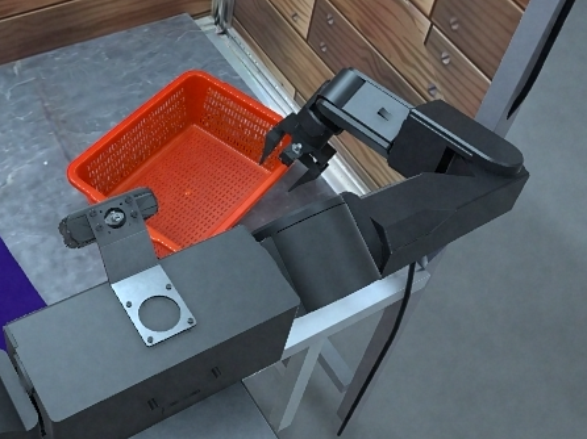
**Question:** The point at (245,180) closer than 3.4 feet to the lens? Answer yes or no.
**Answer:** no

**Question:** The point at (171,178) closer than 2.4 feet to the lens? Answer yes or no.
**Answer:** no

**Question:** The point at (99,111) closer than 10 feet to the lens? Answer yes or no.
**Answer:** yes

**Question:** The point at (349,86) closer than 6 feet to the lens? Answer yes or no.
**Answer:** yes

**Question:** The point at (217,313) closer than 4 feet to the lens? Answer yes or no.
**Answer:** yes

